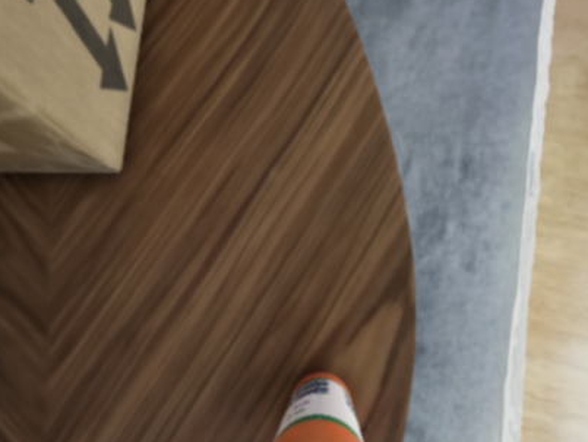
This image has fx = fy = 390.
Estimate the distance from the camera to the surface at column 185, row 365. Use m. Digits only.
0.180
Need depth of the surface at column 259, row 41 from the camera. Use m. Digits only.
0.218
Work out which of the surface at column 421, row 441 and the surface at column 190, row 337 is closer to the camera.
surface at column 190, row 337
Hey, which is nearer the camera, the surface at column 247, row 6 or the surface at column 94, row 413?
surface at column 94, row 413
